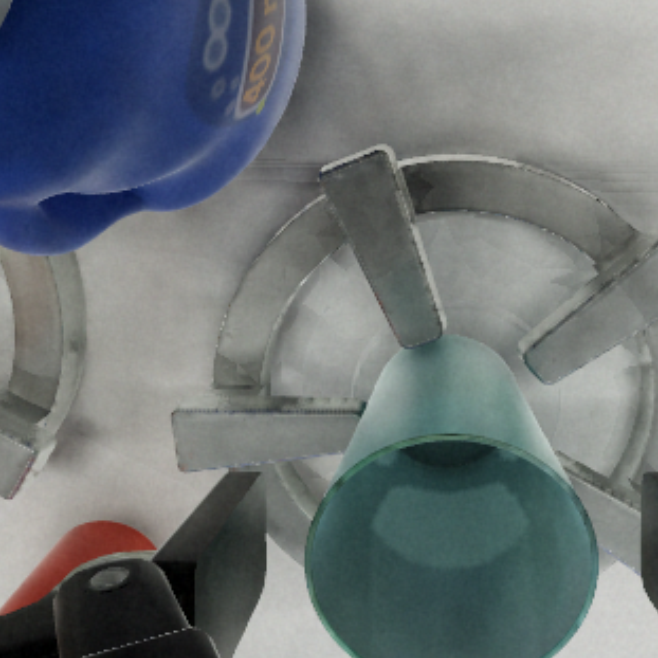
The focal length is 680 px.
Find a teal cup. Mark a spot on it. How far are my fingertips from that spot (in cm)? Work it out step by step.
Where the fingertips would meet: at (448, 508), depth ~ 13.3 cm
Teal cup: at (417, 523), depth ~ 15.8 cm
Forward = object depth - fingertip depth = 15.8 - 13.3 = 2.5 cm
Right of the fingertips ~ -0.6 cm
Down from the fingertips ~ 1.3 cm
Total distance = sqrt(forward**2 + right**2 + down**2) = sqrt(2.5**2 + (-0.6)**2 + 1.3**2) = 2.9 cm
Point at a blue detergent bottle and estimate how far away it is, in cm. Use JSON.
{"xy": [32, 153], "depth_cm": 8.4}
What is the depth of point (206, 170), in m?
0.139
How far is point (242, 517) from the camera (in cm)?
11.0
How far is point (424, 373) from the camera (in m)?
0.145
